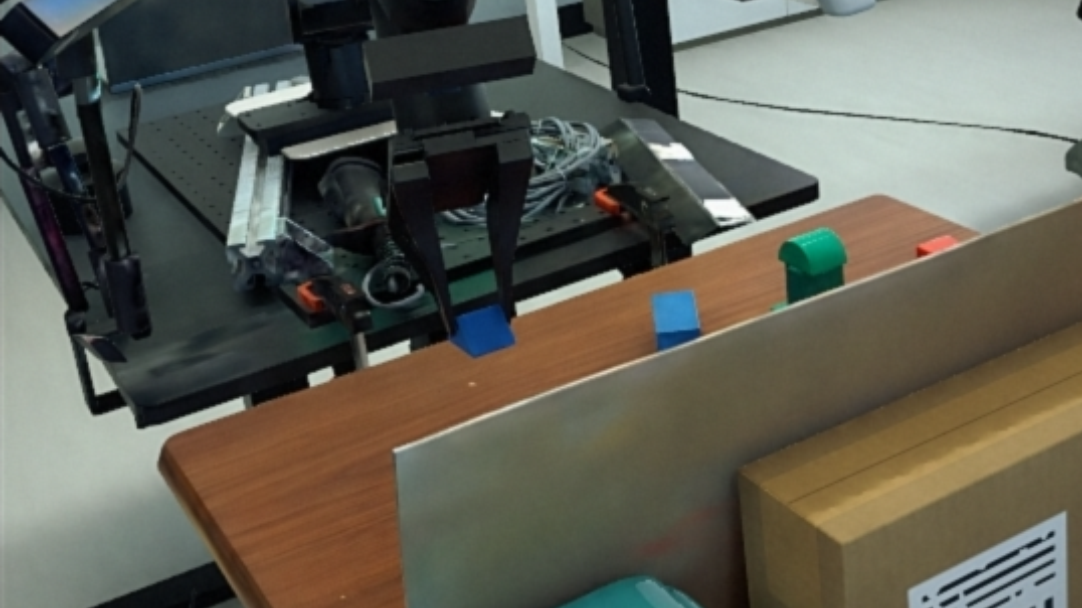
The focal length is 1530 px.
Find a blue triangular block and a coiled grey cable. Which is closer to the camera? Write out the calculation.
Blue triangular block: pixel (487, 329), depth ~ 90.9 cm
Coiled grey cable: pixel (539, 198), depth ~ 131.0 cm
Compare the depths: 90.9 < 131.0
Closer: blue triangular block
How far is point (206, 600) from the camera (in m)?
2.061
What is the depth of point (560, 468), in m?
0.674
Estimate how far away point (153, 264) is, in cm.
131.5
